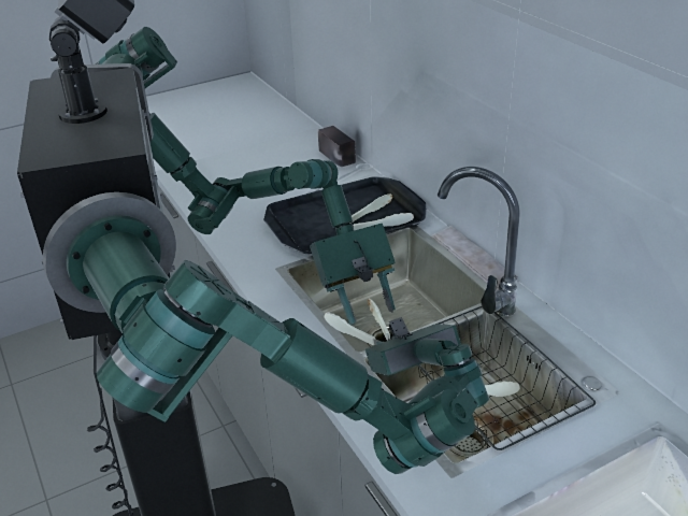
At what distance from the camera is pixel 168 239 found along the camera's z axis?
101.9 cm

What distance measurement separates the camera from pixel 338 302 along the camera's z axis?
6.933 ft

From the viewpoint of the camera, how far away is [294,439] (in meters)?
1.976

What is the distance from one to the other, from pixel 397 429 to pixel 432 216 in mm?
1258

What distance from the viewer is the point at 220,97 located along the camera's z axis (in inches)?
112.95

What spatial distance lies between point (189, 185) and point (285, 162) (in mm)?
795

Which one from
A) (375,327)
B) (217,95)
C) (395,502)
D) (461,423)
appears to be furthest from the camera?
(217,95)

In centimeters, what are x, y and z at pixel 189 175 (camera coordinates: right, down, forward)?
(-32.9, -17.5, 165.0)

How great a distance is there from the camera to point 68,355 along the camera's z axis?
3.000 m

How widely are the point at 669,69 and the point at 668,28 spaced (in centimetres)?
6.8

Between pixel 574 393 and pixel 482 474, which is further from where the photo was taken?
pixel 574 393

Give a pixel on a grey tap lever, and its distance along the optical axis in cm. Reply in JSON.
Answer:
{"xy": [491, 305], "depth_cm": 174.4}

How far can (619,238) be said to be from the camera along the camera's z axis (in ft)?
5.082

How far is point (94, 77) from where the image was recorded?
1234mm

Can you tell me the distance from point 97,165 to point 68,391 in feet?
6.728

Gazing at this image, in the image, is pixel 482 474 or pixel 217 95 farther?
pixel 217 95

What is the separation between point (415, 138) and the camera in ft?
6.957

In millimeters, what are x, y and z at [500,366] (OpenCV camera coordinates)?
(358, 247, 1770)

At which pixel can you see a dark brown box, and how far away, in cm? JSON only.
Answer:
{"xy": [340, 144], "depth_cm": 235.7}
